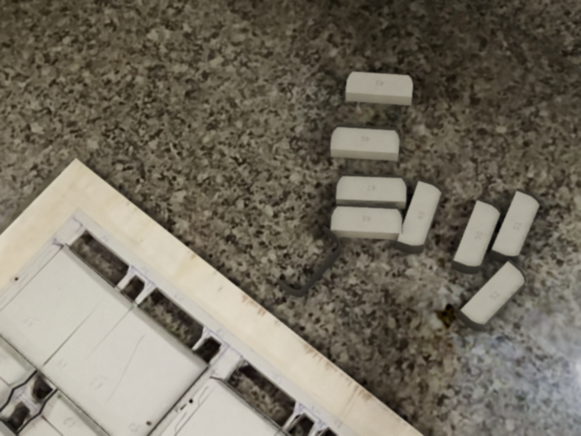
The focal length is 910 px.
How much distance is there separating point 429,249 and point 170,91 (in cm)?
31.8

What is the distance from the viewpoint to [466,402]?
0.81 m

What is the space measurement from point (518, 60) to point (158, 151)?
0.38m

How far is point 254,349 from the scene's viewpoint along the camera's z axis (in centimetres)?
82.6

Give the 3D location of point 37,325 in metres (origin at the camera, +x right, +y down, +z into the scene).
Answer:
(-0.237, 0.100, 0.850)

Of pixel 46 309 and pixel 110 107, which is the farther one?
pixel 110 107

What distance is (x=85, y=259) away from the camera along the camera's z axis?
2.925ft

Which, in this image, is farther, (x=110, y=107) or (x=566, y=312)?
(x=110, y=107)

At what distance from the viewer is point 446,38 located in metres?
0.95

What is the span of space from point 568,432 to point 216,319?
0.33 meters

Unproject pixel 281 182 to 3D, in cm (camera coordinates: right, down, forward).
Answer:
(-0.9, -3.6, 90.7)

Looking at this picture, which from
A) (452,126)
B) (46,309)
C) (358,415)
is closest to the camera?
(358,415)

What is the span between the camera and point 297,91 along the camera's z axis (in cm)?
94.4

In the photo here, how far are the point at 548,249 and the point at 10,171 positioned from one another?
543 millimetres

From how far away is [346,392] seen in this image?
0.81 meters

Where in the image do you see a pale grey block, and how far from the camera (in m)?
(372, 139), 0.897 m

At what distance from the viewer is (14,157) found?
3.082 ft

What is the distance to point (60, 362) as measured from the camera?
835mm
